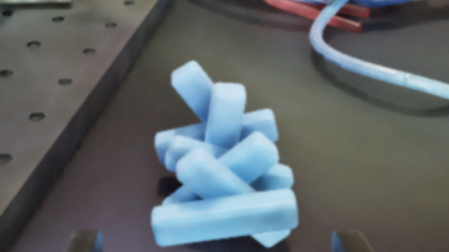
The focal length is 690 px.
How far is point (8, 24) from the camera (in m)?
0.310
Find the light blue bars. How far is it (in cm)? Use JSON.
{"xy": [264, 209], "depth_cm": 18.5}
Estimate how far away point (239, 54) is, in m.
0.310
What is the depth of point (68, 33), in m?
0.301
